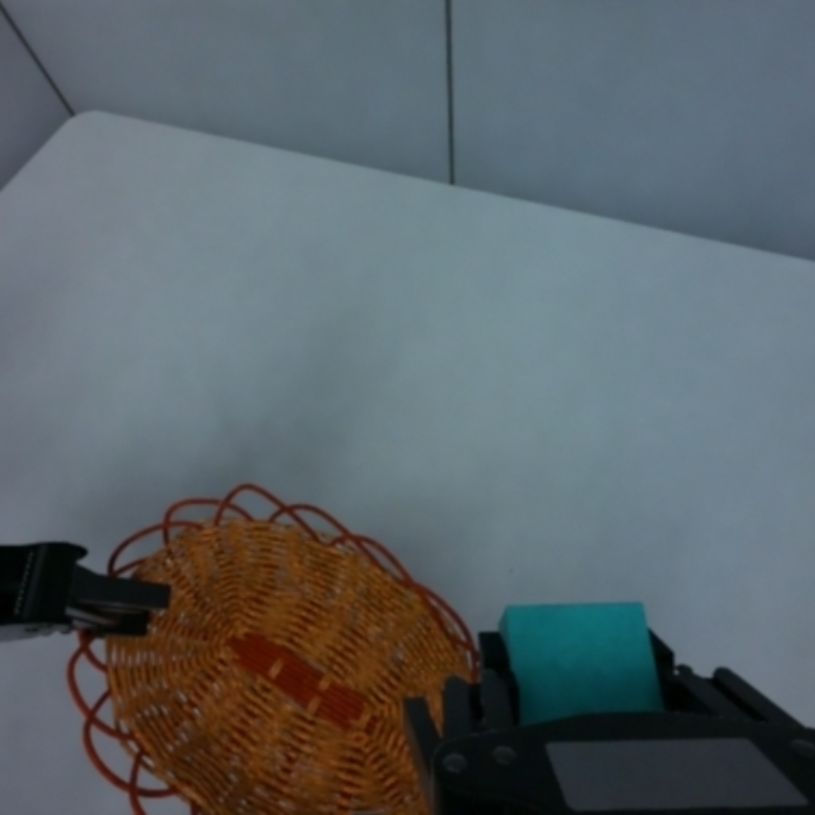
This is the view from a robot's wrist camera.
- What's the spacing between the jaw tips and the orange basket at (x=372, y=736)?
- 4.2 inches
